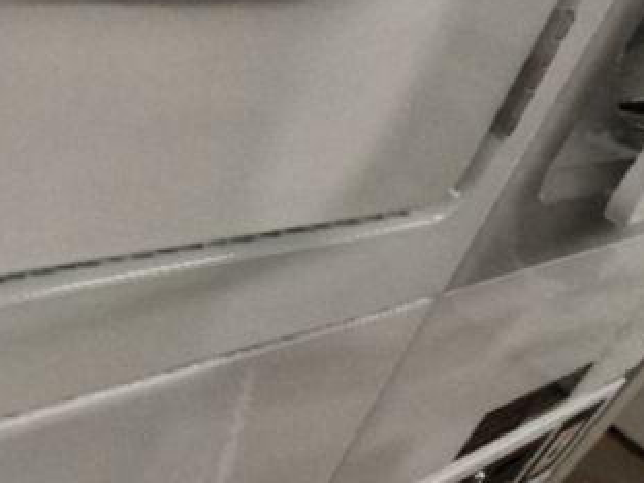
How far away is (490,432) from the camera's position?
837 millimetres

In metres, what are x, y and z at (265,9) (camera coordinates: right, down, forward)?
(-0.021, -0.078, 0.266)

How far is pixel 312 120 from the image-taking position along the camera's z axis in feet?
1.051

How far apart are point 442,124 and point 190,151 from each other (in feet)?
0.510

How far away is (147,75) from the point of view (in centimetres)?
24.5

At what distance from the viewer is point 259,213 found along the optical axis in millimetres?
331

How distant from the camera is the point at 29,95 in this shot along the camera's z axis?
0.216m

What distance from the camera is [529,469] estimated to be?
3.641ft

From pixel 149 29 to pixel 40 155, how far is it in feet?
0.168

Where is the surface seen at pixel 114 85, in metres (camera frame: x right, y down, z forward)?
(-0.065, -0.049, 0.237)

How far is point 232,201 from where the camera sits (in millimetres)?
313

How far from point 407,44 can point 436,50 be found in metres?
0.022

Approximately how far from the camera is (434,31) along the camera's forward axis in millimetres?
345

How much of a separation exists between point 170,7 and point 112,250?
0.091 metres

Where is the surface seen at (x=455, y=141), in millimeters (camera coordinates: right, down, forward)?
(61, -49, 413)

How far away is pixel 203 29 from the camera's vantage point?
0.251 m
